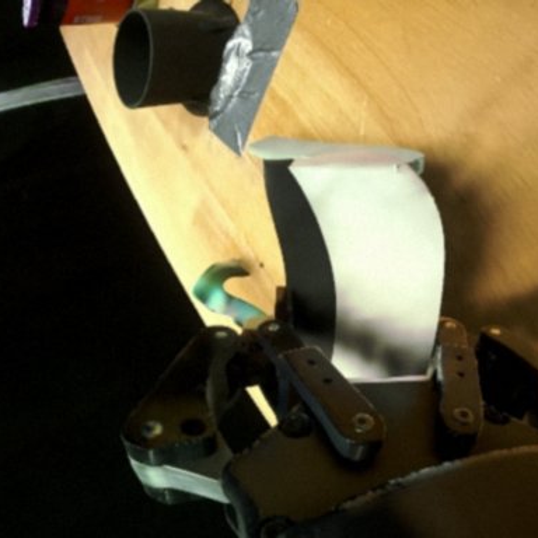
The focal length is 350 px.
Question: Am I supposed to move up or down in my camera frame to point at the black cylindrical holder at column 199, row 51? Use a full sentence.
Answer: The gripper, to aim squarely at the black cylindrical holder at column 199, row 51, must move in the image up.

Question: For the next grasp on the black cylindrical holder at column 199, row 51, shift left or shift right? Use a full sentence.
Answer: Relative to the gripper, the black cylindrical holder at column 199, row 51 is on the left.

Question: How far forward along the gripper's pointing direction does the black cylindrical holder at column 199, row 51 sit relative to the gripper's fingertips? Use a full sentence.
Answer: Ignoring sideways offset, the black cylindrical holder at column 199, row 51 is ahead of the fingertips along the tool axis by 89 mm.

